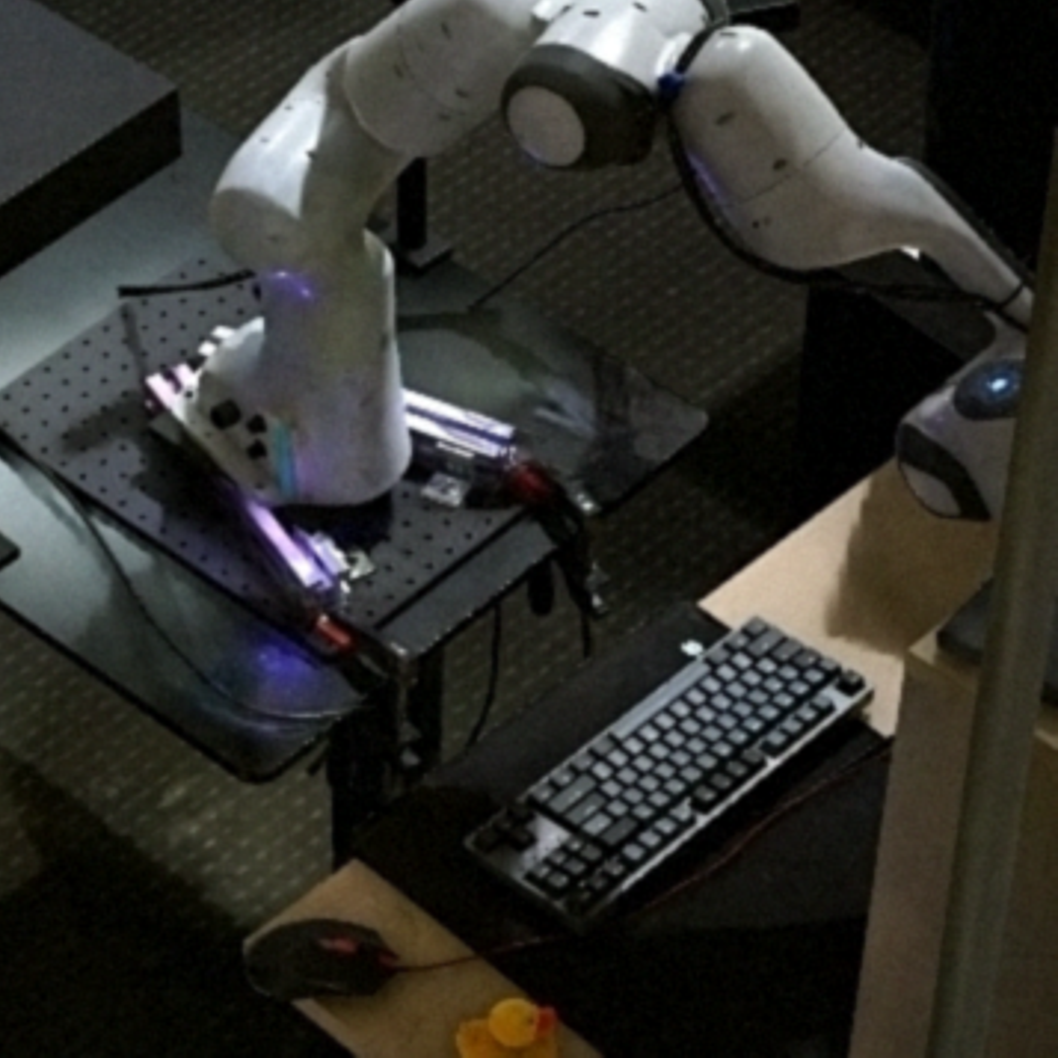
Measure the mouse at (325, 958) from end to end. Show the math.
Real span ≈ 12.0 cm
Opposite edges: (243, 962), (396, 956)
Span in pixels = sqrt((396 - 243)^2 + (962 - 956)^2) = 153 px
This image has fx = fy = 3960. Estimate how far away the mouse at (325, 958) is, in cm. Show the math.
Distance = focal length * real span / span in pixels = 3960 * 12.0 / 153 = 310.6 cm
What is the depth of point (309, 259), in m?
3.180
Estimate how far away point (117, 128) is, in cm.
378.1
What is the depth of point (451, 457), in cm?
349.9
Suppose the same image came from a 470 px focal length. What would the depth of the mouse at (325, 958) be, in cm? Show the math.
Distance = focal length * real span / span in pixels = 470 * 12.0 / 153 = 36.9 cm
